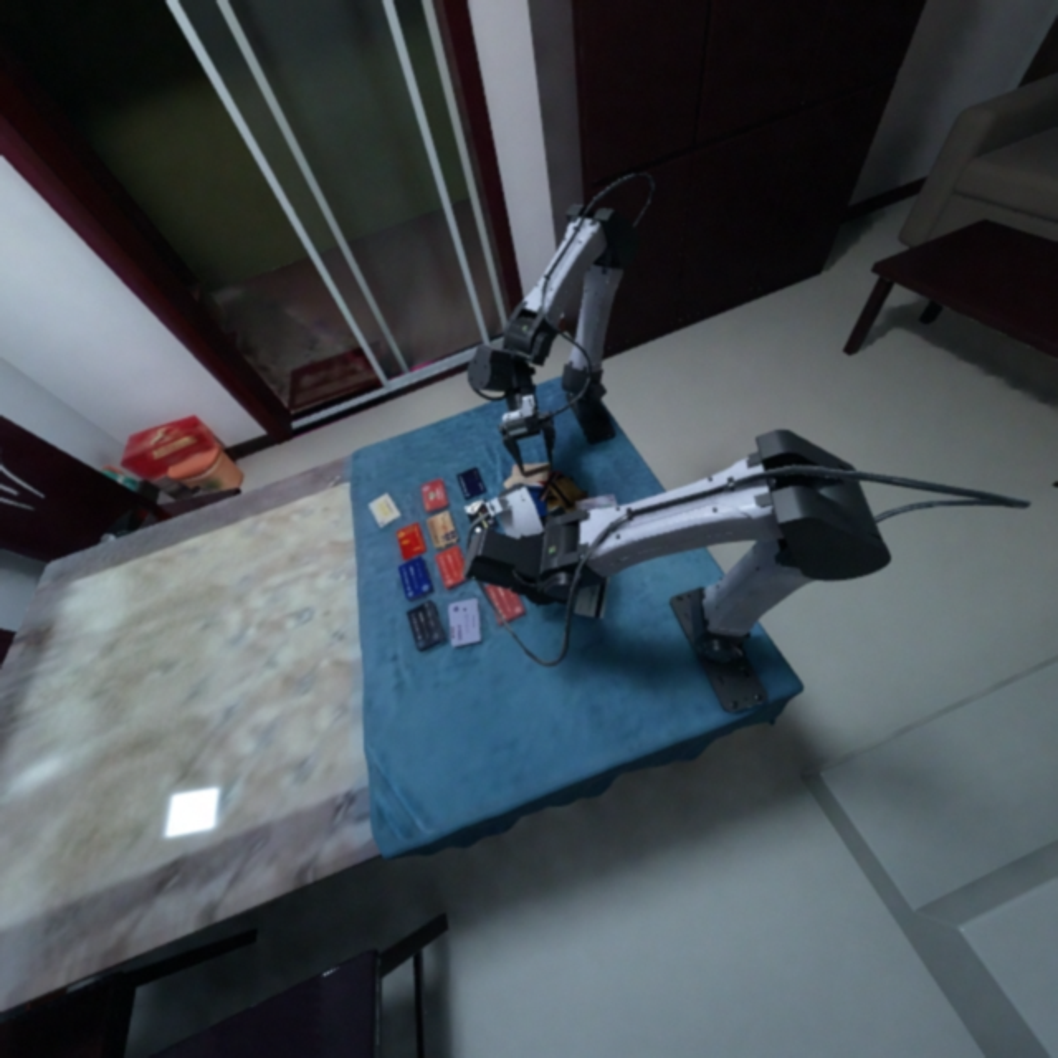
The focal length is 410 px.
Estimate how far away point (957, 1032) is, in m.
0.89
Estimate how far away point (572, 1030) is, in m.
0.99
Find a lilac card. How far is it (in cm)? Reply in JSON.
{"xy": [467, 632], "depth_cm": 76.6}
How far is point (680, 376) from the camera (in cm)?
219.6
